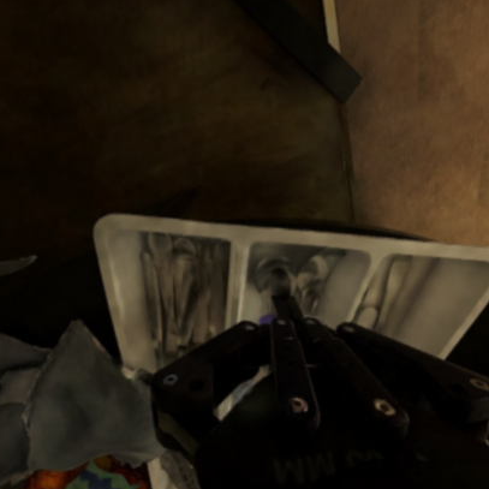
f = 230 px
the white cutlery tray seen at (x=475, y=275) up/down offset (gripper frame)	0.8 inches up
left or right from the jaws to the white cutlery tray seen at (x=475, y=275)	Right
